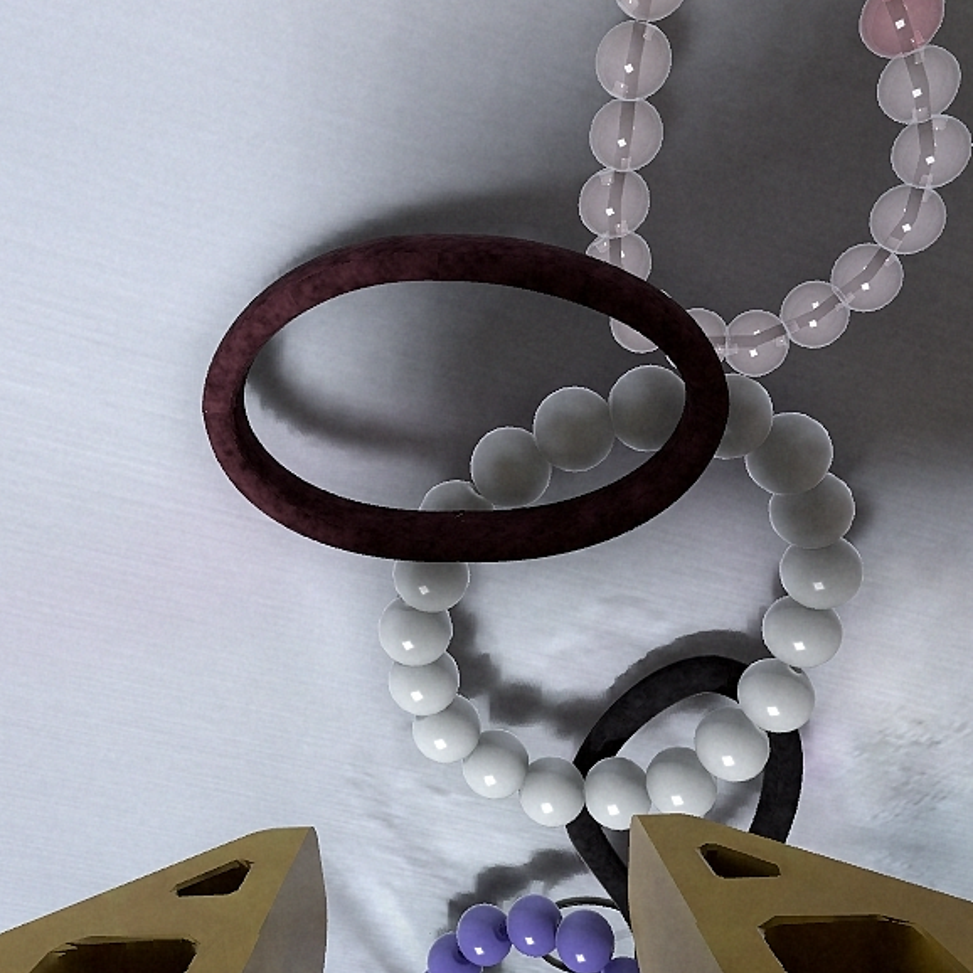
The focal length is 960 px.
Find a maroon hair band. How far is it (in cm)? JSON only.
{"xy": [236, 433], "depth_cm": 11.3}
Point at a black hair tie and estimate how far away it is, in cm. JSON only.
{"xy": [667, 680], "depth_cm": 13.9}
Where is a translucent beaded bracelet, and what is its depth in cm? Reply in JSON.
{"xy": [887, 24], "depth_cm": 9.3}
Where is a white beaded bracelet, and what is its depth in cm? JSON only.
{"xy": [766, 694], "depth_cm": 12.9}
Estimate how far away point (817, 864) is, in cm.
7.6
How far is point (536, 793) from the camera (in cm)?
14.0
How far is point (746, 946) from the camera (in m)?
0.065
